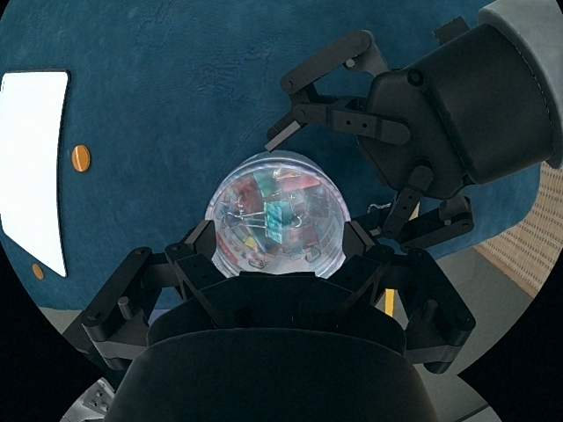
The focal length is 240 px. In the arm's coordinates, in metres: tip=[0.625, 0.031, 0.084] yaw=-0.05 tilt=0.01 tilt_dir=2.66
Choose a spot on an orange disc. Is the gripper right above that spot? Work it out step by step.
Orange disc: pixel (82, 160)
Spot straight below the gripper: (280, 216)
Error right in the picture ~ -0.223 m
Error up in the picture ~ 0.053 m
Picture right, in the arm's axes = (cos(yaw), sin(yaw)) = (cos(-0.05), sin(-0.05)) = (0.999, -0.050)
Picture up, in the arm's axes = (-sin(yaw), cos(yaw)) = (0.050, 0.999)
Move = error right * picture right + error up * picture up = -0.223 * (0.999, -0.050) + 0.053 * (0.050, 0.999) = (-0.220, 0.064) m
Goal = tip + move = (0.625, 0.031) + (-0.220, 0.064) = (0.405, 0.095) m
Distance to move = sqrt((-0.220)**2 + 0.064**2) = 0.229 m
Lined up (within 0.02 m)? 0.229 >= 0.02, so no
